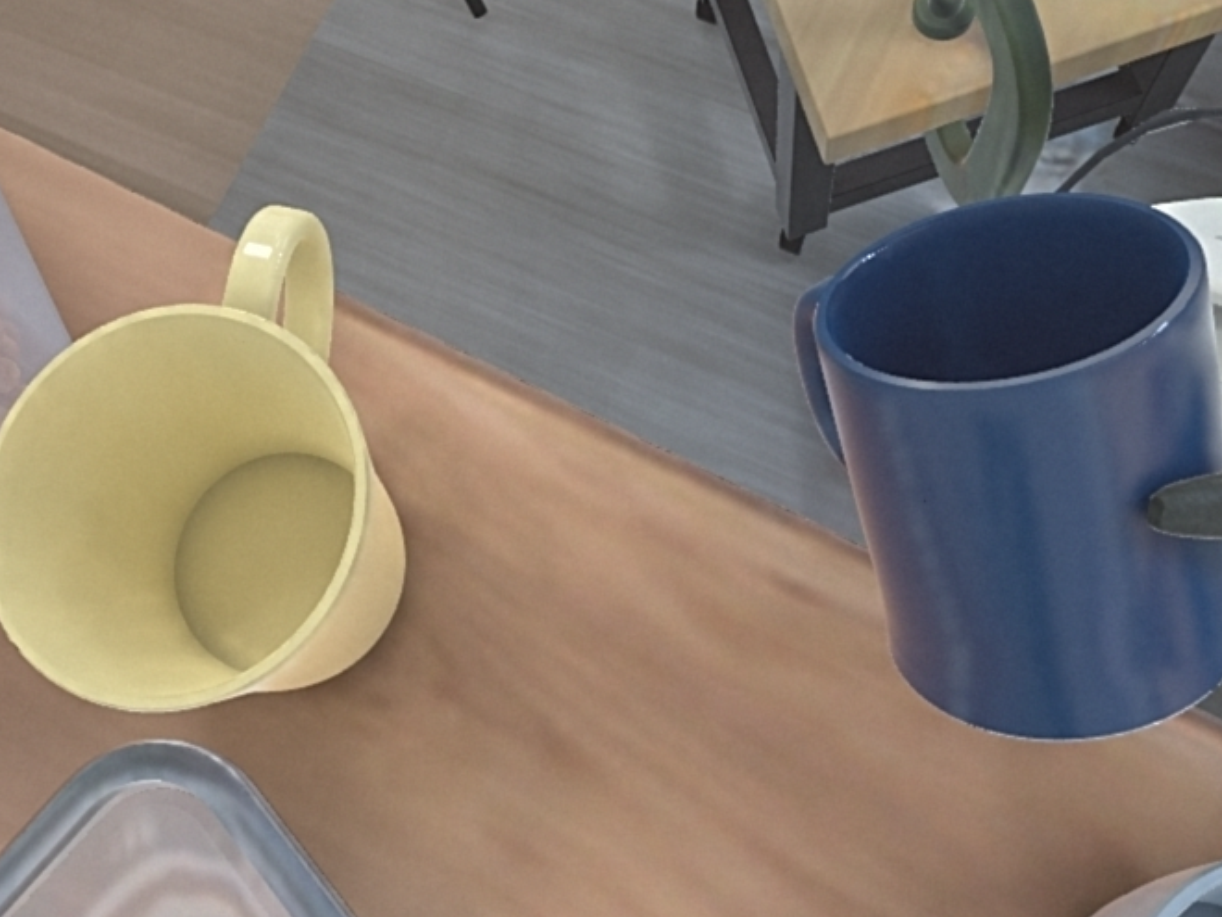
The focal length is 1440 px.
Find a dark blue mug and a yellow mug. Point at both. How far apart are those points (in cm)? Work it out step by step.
Dark blue mug: at (971, 415), depth: about 28.4 cm
Yellow mug: at (200, 467), depth: about 47.0 cm
Difference across the image: about 18.9 cm
Depth difference = 47.0 - 28.4 = 18.6 cm
Straight-line distance = sqrt(difference across the image^2 + depth difference^2) = sqrt(18.9^2 + 18.6^2) = 26.5 cm
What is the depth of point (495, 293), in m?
1.49
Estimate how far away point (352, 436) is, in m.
0.37
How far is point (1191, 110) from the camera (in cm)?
44.1
